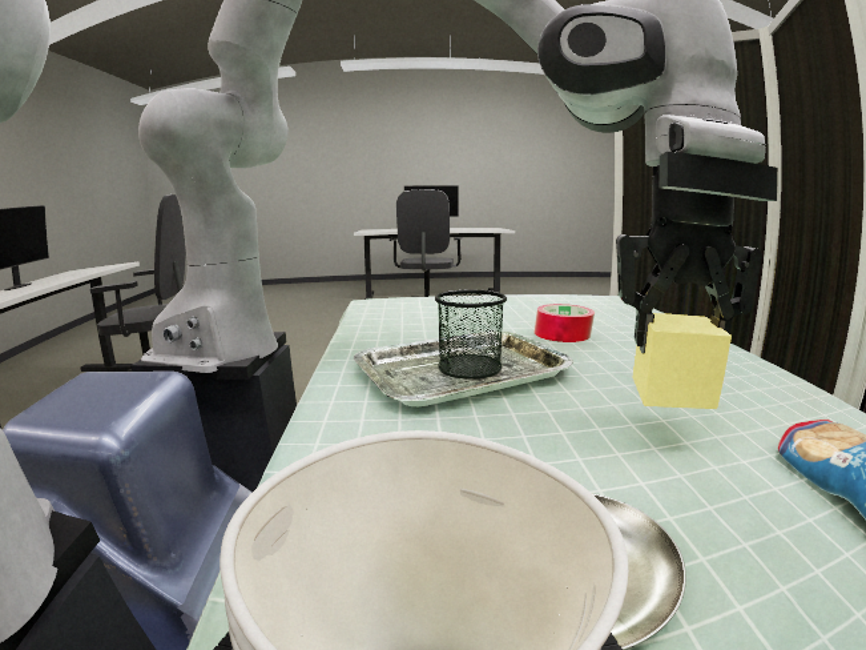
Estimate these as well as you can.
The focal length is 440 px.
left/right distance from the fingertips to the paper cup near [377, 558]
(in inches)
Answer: Left by 0.5 inches.
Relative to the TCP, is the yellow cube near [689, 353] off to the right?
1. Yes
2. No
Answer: 1
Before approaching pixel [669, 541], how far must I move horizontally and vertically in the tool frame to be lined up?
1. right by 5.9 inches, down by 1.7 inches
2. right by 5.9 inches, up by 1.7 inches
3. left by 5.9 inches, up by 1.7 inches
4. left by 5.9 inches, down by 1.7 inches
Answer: 1
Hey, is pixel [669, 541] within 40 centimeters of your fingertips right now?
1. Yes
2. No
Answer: 1
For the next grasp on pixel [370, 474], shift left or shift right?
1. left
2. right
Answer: 1
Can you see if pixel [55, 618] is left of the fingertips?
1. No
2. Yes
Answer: 2
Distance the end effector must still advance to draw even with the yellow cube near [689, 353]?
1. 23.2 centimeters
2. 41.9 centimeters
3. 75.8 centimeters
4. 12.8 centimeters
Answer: 1
